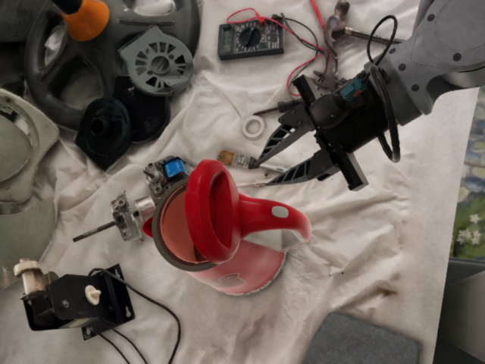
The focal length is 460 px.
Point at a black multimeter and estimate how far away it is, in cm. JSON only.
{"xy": [246, 32], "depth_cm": 89.3}
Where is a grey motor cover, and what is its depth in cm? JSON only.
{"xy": [132, 49], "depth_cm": 92.6}
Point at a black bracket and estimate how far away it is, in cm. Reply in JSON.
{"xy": [41, 301], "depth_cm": 74.7}
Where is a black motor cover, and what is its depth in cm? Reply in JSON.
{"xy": [147, 108], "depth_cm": 91.1}
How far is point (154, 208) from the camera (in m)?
0.84
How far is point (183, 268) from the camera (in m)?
0.58
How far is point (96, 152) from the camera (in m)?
0.93
